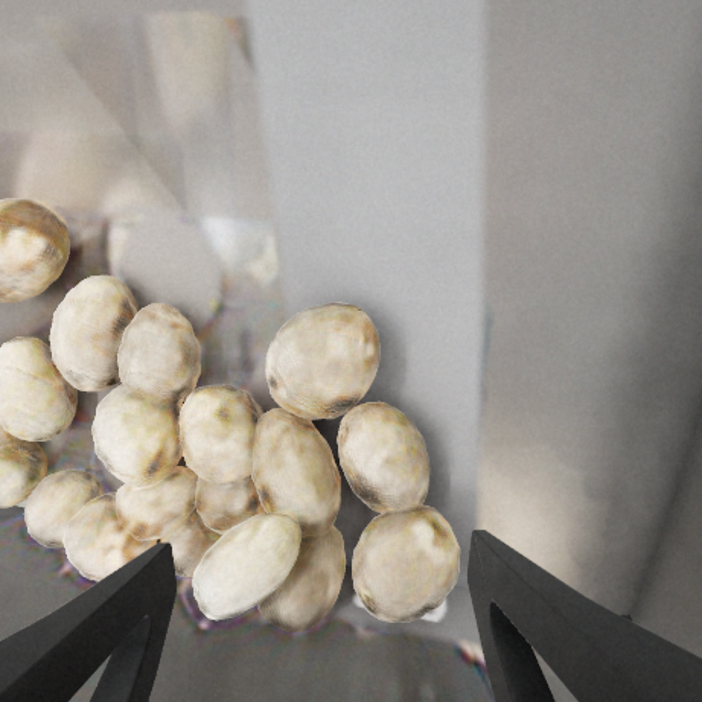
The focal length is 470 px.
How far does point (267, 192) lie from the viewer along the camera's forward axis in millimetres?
204

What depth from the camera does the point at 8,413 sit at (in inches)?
8.91

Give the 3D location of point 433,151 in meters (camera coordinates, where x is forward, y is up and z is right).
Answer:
(0.188, 0.079, 0.032)

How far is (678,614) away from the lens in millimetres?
204

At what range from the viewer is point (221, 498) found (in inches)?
8.75

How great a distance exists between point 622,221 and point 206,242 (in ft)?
0.575

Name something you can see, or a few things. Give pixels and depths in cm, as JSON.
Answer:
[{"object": "root vegetable", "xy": [314, 373], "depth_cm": 18.5}]

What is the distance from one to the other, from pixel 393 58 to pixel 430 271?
0.083 metres

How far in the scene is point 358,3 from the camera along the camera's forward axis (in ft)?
0.575

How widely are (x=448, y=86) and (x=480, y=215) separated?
0.050 meters

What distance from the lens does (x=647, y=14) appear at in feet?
0.536

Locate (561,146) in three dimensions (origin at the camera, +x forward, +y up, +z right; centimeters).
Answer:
(18.0, 7.7, 7.9)

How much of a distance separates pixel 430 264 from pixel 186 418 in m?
0.130

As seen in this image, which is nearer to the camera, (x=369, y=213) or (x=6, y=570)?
(x=369, y=213)

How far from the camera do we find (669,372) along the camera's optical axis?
20.1 centimetres

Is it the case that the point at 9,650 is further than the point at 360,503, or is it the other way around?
the point at 360,503

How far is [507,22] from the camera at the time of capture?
17.0 centimetres

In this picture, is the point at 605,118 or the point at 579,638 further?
the point at 605,118
